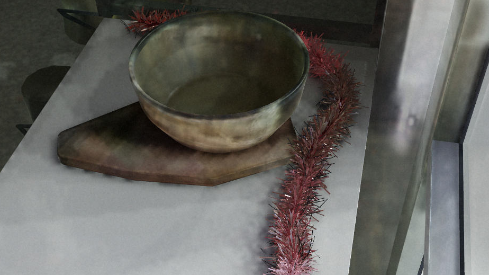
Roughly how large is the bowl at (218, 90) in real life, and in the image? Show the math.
Real size ≈ 31.0 cm
Edge pixels: (130, 81), (305, 81)
Size in the image = 305 - 130 = 175 px
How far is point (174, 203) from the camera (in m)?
1.11
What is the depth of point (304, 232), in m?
1.03
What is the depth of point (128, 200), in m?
1.12
